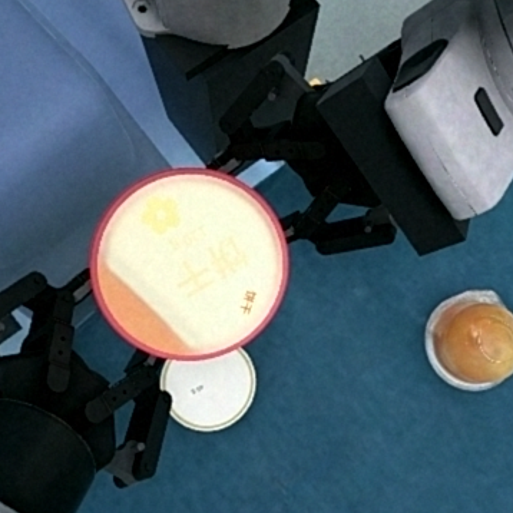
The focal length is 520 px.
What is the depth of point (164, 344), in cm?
32.0
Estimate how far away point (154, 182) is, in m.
0.303
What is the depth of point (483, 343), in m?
0.436
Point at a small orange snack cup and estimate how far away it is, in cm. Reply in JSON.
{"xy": [476, 351], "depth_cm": 43.6}
